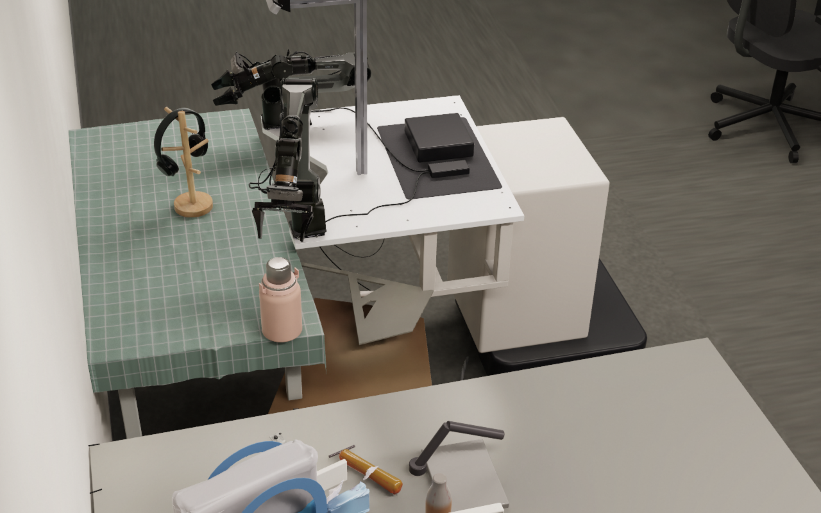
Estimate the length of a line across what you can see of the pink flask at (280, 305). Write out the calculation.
True span ≈ 10.4 cm
Edge pixels: (260, 307), (301, 304)
Span in pixels = √((301 − 260)² + (307 − 304)²) = 41 px
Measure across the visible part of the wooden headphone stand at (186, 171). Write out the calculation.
True span ≈ 32.7 cm
Edge pixels: (182, 111), (190, 217)
Span in pixels = √((190 − 182)² + (217 − 111)²) = 106 px
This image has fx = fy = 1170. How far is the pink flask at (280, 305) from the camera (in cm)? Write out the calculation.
Depth = focal length × true span ÷ span in pixels = 1170 × 10.4 ÷ 41 = 296.8 cm
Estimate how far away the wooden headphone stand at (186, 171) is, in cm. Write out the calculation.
Depth = focal length × true span ÷ span in pixels = 1170 × 32.7 ÷ 106 = 360.9 cm
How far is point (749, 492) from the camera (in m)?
2.572
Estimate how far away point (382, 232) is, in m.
3.325
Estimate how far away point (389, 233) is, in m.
3.327
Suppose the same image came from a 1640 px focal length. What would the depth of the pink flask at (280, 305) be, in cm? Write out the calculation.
Depth = focal length × true span ÷ span in pixels = 1640 × 10.4 ÷ 41 = 416.0 cm
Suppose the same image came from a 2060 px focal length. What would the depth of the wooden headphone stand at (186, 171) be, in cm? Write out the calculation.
Depth = focal length × true span ÷ span in pixels = 2060 × 32.7 ÷ 106 = 635.5 cm
